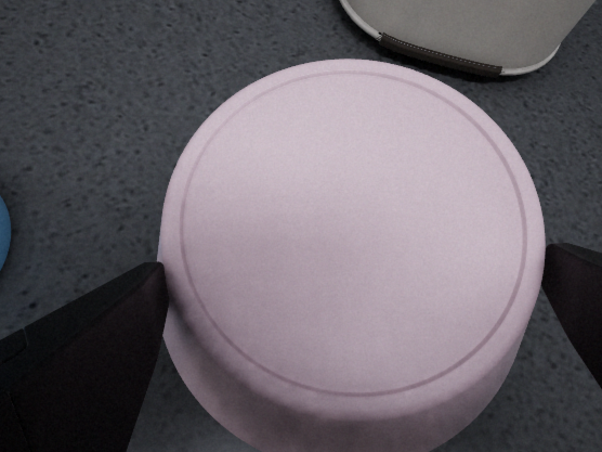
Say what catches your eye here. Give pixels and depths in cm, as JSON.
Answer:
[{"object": "pink bowl", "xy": [332, 244], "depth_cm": 10.6}]

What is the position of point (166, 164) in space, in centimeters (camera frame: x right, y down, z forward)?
(-6.3, -2.9, 22.3)

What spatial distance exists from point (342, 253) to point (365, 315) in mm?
14

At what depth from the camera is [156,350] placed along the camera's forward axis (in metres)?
0.098

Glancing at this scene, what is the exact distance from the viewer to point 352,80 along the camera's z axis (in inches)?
4.76

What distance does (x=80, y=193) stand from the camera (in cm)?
21.1

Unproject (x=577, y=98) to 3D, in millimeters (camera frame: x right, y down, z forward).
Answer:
(162, -75, 281)

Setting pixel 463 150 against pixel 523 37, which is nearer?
pixel 463 150

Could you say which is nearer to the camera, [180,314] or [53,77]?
[180,314]

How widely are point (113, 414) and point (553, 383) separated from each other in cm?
19.8

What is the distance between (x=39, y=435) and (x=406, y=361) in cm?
6.6

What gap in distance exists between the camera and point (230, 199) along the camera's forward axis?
11.0cm

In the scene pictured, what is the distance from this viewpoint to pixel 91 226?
206 millimetres

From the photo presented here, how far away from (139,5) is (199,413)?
0.208 meters

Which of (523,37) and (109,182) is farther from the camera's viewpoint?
(523,37)

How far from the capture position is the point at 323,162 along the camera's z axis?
0.113 m

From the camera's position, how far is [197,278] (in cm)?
10.4

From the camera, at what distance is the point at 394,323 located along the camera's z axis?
3.96 inches
